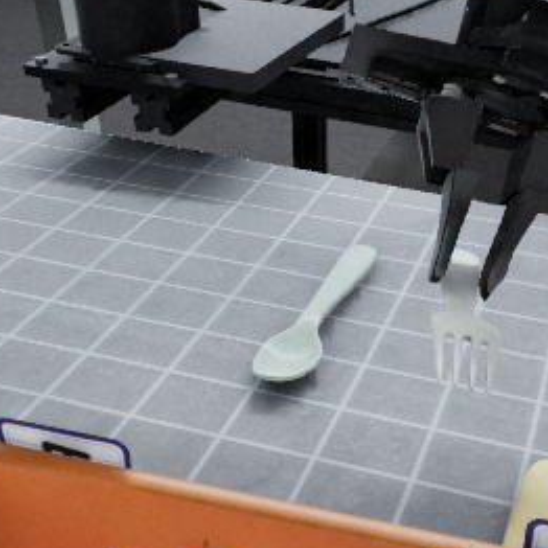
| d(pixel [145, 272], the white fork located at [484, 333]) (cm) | 30.0 |
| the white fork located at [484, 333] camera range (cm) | 28.1 |
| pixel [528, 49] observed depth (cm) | 32.8 |
